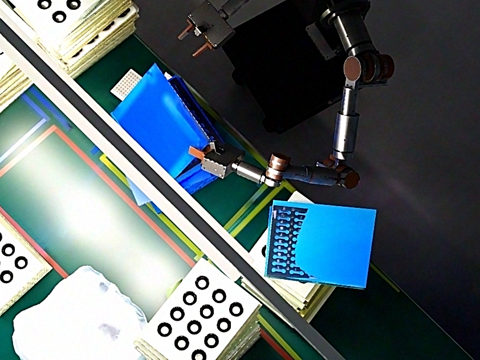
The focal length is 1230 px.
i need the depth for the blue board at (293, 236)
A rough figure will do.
About 4.1 m

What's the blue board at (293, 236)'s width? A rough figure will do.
About 0.3 m

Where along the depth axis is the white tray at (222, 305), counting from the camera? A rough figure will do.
About 4.0 m

